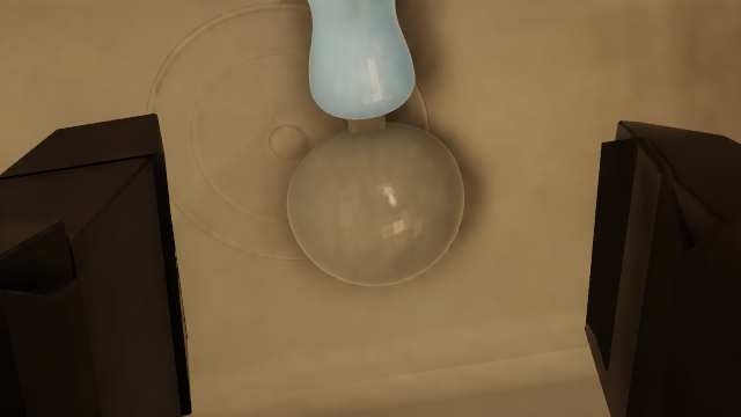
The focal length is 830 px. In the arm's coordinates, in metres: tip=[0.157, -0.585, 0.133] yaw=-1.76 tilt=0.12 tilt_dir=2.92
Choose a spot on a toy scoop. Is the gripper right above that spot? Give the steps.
Toy scoop: at (360, 217)
Where the gripper would land: (378, 30)
Offset right in the image ≈ -0.004 m
Offset up in the image ≈ -0.034 m
Image right, in the arm's axes = (cos(yaw), sin(yaw)) = (cos(-1.76), sin(-1.76)) = (-0.188, -0.982)
Image up, in the arm's axes = (-sin(yaw), cos(yaw)) = (0.982, -0.188)
Move = offset right × image right + offset up × image up = -0.004 × (-0.188, -0.982) + (-0.034) × (0.982, -0.188) = (-0.033, 0.010) m
Target = tip + move = (0.157, -0.585) + (-0.033, 0.010) = (0.124, -0.575) m
Distance to move = √((-0.033)² + 0.010²) = 0.034 m
Lined up (within 0.02 m)? 0.034 ≥ 0.02, so no
